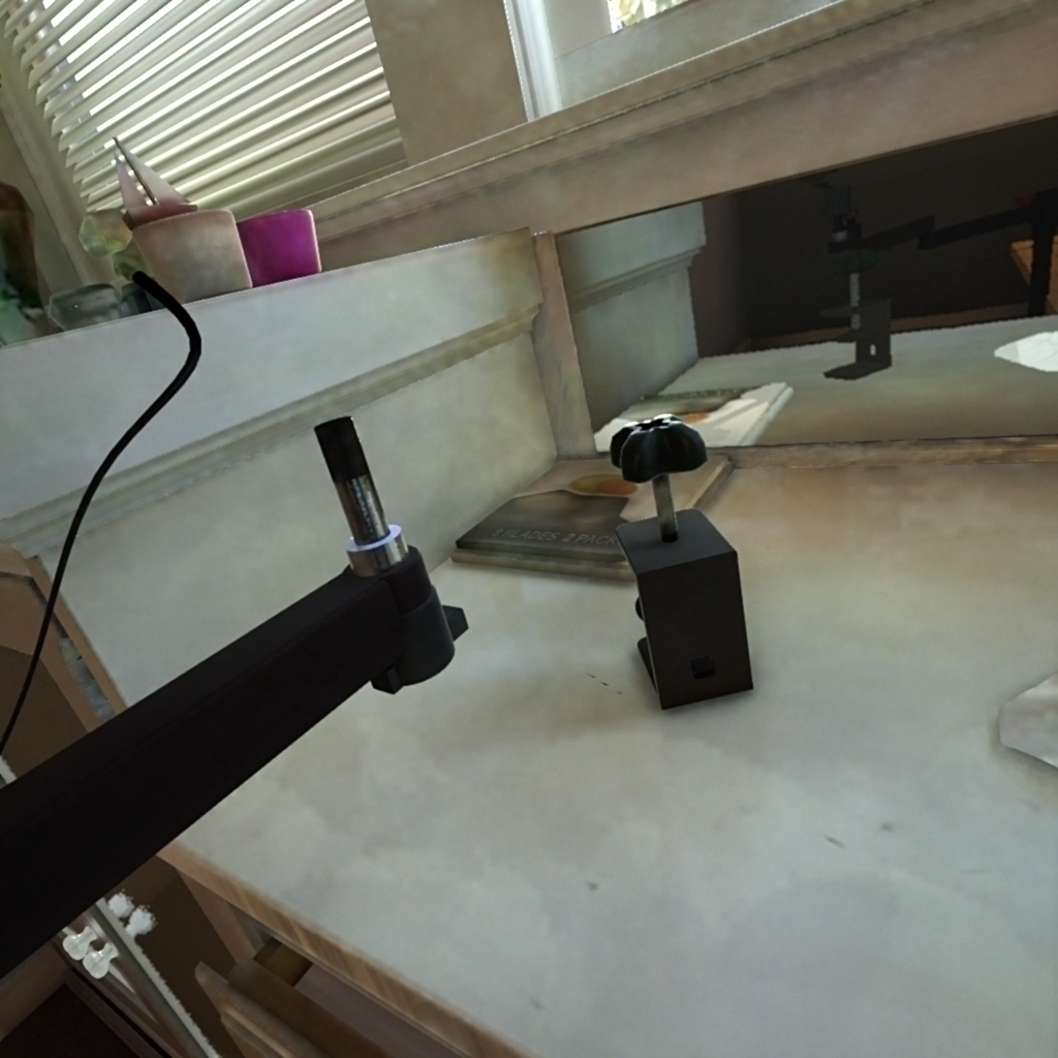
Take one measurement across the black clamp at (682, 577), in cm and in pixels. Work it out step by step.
True size ~ 12.9 cm
Edges: (651, 419), (707, 700)
Apparent size = sqrt((707 - 651)**2 + (700 - 419)**2) = 287 px
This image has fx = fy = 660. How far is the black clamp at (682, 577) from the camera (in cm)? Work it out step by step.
Distance = focal length * true size / apparent size = 660 * 12.9 / 287 = 29.7 cm
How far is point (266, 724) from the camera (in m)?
0.160
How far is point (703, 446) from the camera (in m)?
0.265
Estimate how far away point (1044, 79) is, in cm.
36.1
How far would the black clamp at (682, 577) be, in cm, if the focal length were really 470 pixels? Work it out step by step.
Distance = focal length * true size / apparent size = 470 * 12.9 / 287 = 21.1 cm
